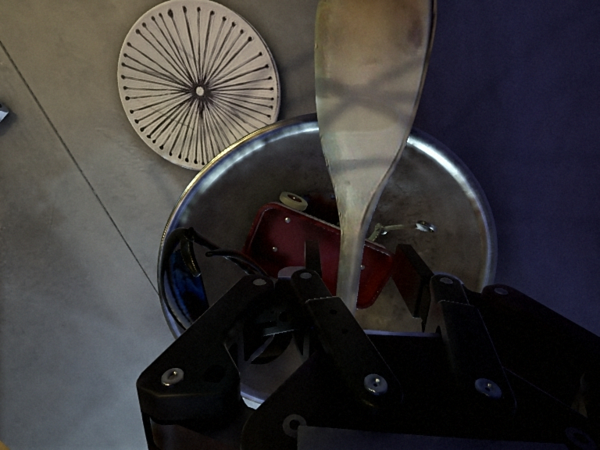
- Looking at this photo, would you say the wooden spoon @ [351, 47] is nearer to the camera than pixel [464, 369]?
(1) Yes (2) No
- 2
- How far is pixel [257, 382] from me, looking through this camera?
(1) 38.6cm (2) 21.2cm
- 2
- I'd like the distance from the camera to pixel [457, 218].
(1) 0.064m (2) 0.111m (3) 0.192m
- 3
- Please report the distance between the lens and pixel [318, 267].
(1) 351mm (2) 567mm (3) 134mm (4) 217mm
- 3
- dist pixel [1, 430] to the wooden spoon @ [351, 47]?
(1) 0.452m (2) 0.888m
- 1
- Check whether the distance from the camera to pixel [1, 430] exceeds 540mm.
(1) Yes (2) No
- 2
